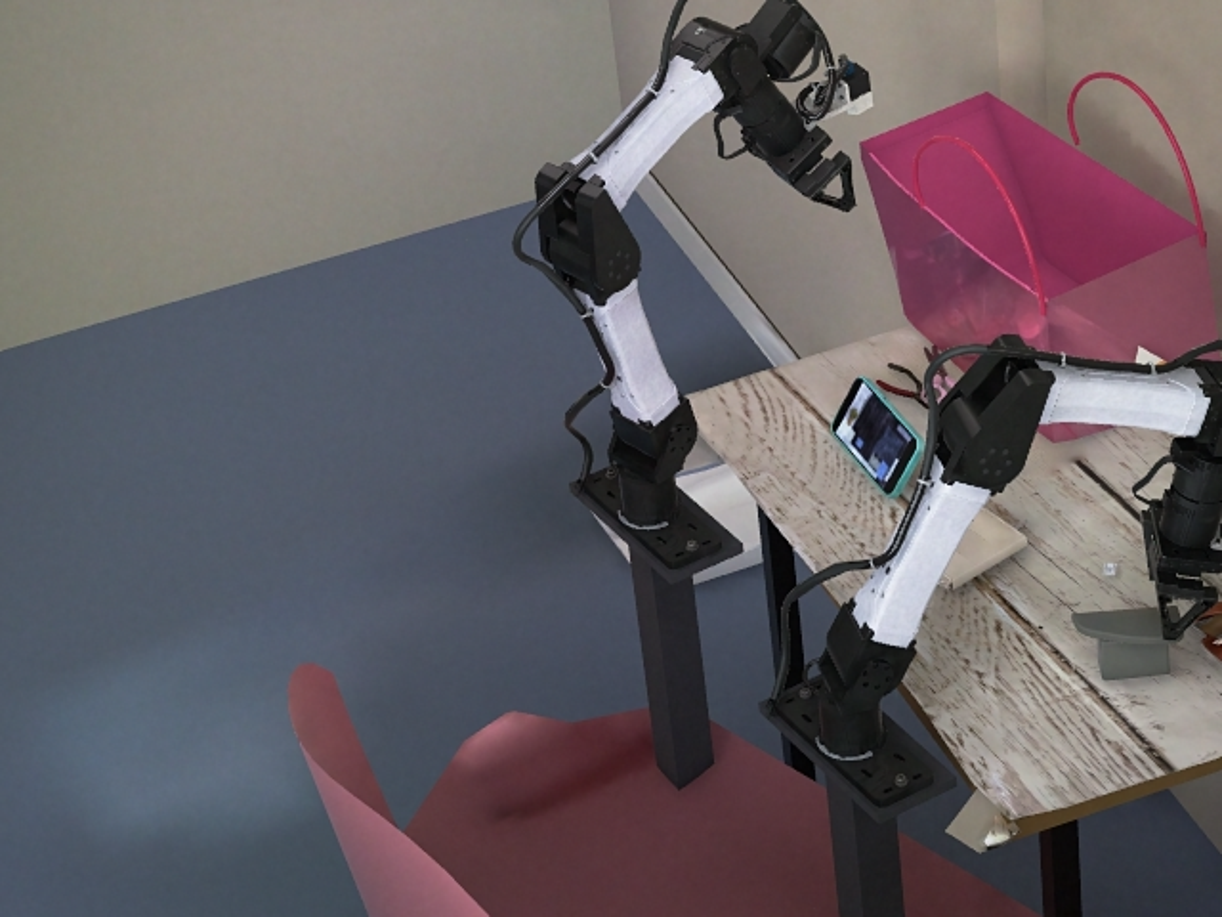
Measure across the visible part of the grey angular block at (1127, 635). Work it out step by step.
Physical size: about 7.1 cm
Edge pixels: (1126, 609), (1131, 678)
Size in pixels = sqrt((1131 - 1126)^2 + (678 - 609)^2) = 69 px
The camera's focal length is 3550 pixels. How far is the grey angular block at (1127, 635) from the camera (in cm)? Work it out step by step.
Distance = focal length * physical size / size in pixels = 3550 * 7.1 / 69 = 365.3 cm
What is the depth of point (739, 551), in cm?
391.8
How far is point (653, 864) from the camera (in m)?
4.082
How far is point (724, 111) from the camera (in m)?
3.787
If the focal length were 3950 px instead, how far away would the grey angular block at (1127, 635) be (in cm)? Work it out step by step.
Distance = focal length * physical size / size in pixels = 3950 * 7.1 / 69 = 406.4 cm
